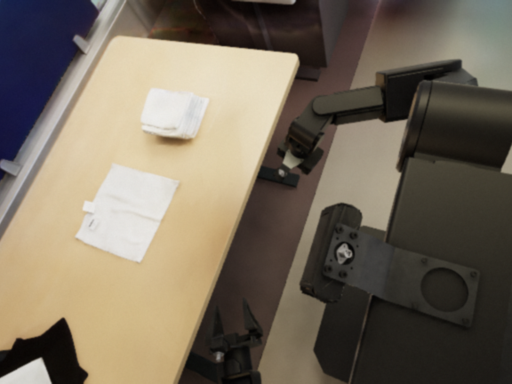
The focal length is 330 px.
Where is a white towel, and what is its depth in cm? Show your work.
Location: (119, 220)
Opposite edges: (104, 250), (142, 171)
Apparent size = √((142 - 104)² + (250 - 171)²) = 88 px
Real size ≈ 29.6 cm
Distance = focal length × real size / apparent size = 330 × 29.6 / 88 = 111.0 cm
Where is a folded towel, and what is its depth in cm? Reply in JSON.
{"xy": [171, 110], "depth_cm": 114.3}
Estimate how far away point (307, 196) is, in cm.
176.9
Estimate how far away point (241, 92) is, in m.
1.180
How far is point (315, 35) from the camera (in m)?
1.790
